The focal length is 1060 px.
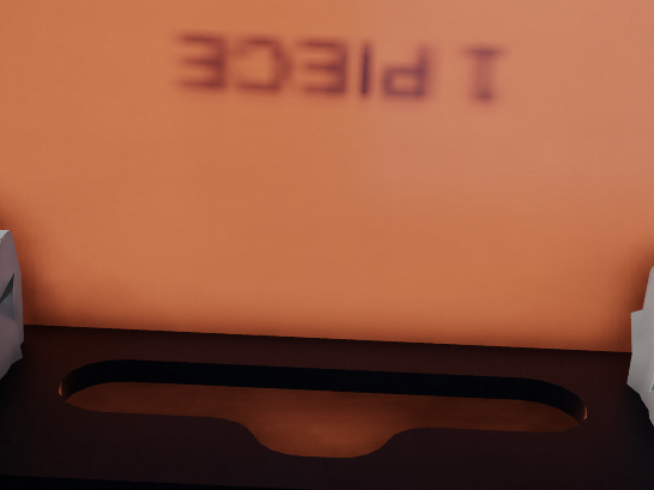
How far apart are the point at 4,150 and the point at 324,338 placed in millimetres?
25

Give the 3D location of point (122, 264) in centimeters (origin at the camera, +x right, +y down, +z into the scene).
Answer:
(-1.4, 0.1, 7.2)

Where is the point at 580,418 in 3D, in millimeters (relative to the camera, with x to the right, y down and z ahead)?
(16, 11, 66)

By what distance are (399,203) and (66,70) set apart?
2.3cm

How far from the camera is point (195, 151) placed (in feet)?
0.227

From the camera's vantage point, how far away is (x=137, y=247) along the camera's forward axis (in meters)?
0.072

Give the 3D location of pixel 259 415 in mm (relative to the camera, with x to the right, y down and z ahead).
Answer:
(-5, 12, 75)

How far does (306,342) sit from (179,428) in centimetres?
1.5

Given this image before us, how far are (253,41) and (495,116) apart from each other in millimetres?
16

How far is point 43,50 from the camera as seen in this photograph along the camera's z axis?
0.067 m

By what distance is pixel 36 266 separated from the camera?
0.237 feet

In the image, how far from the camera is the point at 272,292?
7.2 cm

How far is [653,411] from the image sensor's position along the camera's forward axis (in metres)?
0.063

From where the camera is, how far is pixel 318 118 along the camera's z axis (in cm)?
6.8

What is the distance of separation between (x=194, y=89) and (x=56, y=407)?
0.071 ft

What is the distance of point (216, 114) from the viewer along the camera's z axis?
0.225ft

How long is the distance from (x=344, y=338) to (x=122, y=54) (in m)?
0.024

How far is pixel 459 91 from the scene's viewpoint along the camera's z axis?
0.222ft
